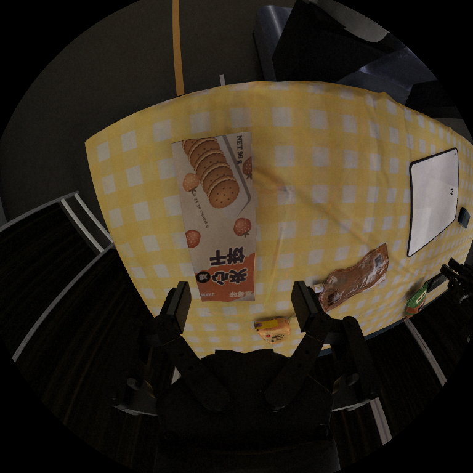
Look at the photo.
Left or right: which way must the jaws travel to line up with the orange tape measure? Reply in plain English. -> Right.
Left or right: which way must the jaws travel to line up with the brown packet located at (x=375, y=262)? Reply in plain English. -> Right.
Left or right: which way must the jaws travel to line up with the biscuit box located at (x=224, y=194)? Reply in plain English. -> Left.
Left or right: which way must the jaws travel to line up with the spot at (x=217, y=299)? Reply in plain English. -> Left.
Left or right: which way must the jaws travel to line up with the spot at (x=395, y=171)? Reply in plain English. -> Right.
Left or right: which way must the jaws travel to line up with the spot at (x=242, y=330)? Reply in plain English. -> Right.
Determine the axial distance between the fingertips and the brown packet located at (x=375, y=262). Round it. Reply in plain English. -> That'd be 11 cm.
